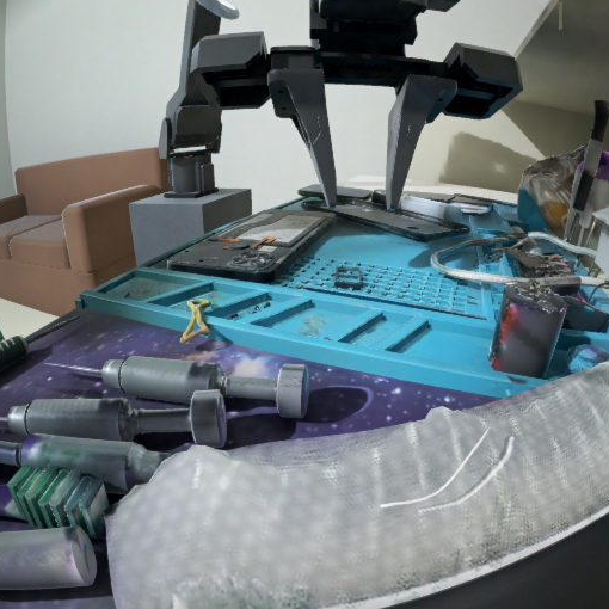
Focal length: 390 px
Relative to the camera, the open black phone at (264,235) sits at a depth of 11 in.
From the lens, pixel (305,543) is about 3 in away.
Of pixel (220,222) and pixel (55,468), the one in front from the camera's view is pixel (55,468).
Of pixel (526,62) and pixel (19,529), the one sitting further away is pixel (526,62).
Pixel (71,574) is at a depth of 2 in.
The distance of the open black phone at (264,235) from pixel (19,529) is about 9 in.
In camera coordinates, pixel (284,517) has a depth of 3 in.
